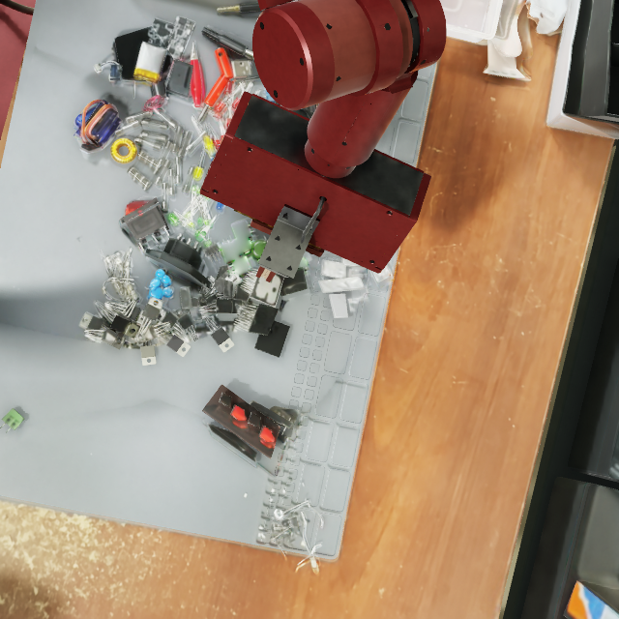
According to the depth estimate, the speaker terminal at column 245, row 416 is 1122 mm from the camera.
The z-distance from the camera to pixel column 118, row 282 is 1131 mm.
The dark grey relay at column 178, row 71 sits 1139 mm from the camera.
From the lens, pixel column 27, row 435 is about 1122 mm away.
